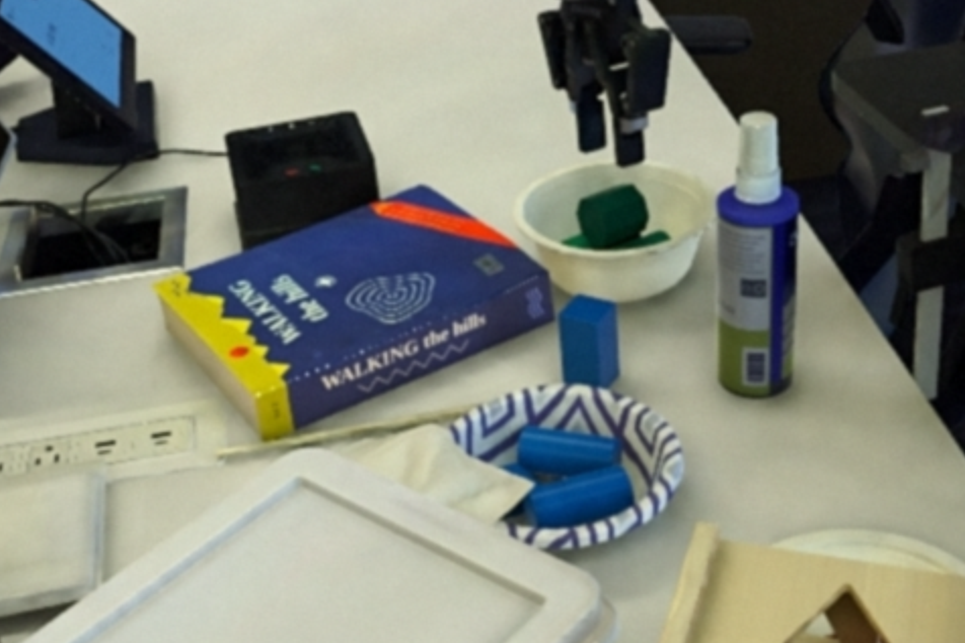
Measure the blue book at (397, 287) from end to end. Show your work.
True span ≈ 24.7 cm
Endpoints: (201, 366), (512, 242)
Apparent span = √((512 − 201)² + (366 − 242)²) = 335 px
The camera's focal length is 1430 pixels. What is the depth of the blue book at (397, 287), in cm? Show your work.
Depth = focal length × true span ÷ apparent span = 1430 × 24.7 ÷ 335 = 105.4 cm
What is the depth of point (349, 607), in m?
0.645
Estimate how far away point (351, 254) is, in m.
1.088
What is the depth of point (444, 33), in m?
1.607
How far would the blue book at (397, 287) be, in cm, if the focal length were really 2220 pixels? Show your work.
Depth = focal length × true span ÷ apparent span = 2220 × 24.7 ÷ 335 = 163.7 cm
